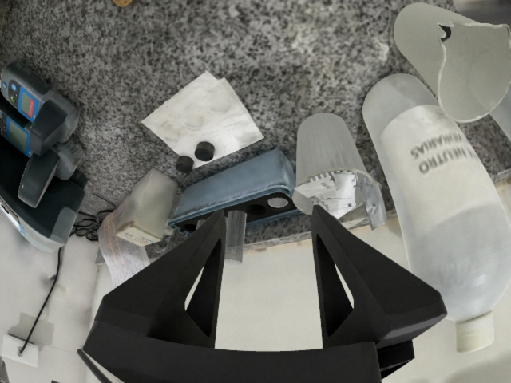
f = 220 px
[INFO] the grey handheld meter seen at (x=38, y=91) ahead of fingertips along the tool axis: 111mm
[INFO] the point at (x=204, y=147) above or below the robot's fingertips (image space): Above
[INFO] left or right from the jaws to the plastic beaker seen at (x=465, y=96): Right
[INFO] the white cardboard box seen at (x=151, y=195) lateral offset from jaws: 166mm to the left
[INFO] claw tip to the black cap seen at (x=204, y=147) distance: 177mm
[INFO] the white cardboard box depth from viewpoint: 302mm
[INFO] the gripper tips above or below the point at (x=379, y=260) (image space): Above
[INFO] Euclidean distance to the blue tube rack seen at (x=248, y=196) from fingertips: 127mm
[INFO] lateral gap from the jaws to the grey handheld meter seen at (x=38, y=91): 284mm to the left
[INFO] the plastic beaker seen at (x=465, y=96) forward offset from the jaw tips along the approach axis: 61mm
